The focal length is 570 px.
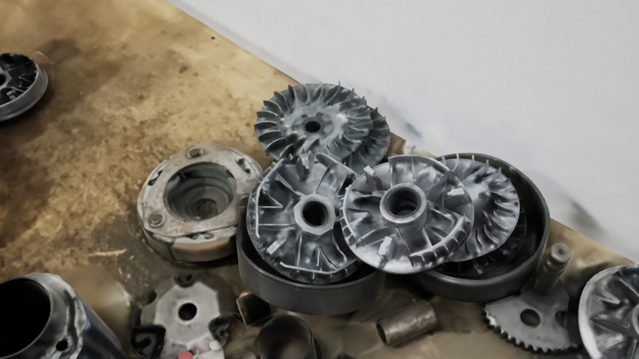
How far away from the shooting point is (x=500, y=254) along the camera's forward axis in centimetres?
47.0

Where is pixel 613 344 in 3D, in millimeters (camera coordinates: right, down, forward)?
(220, 123, 423)

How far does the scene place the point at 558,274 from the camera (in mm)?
433

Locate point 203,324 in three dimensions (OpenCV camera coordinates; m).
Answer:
(-0.096, 0.120, 0.470)

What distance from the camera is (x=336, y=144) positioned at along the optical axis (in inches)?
21.71

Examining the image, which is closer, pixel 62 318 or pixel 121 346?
pixel 62 318

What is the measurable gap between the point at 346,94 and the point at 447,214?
0.676 feet

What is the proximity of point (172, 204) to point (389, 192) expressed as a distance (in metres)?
0.211

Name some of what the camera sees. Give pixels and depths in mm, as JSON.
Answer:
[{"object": "silver variator", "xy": [269, 212], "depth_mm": 486}, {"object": "metal bushing", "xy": [400, 320], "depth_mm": 449}, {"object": "worn clutch assembly", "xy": [179, 222], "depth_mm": 508}, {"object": "dull ramp plate", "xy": [161, 331], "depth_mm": 468}, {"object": "grey kick starter gear", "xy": [553, 336], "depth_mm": 447}, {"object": "fan pulley", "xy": [341, 131], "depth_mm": 572}]

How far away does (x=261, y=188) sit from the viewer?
488 mm

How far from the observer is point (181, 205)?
54.6 centimetres

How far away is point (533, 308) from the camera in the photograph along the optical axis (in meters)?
0.462

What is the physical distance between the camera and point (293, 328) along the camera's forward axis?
1.477 feet

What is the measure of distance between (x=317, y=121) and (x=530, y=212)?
22.5cm

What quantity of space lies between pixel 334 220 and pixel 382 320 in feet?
0.299

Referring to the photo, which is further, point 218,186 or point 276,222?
point 218,186

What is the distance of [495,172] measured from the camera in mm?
486

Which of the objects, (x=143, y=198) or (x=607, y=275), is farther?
(x=143, y=198)
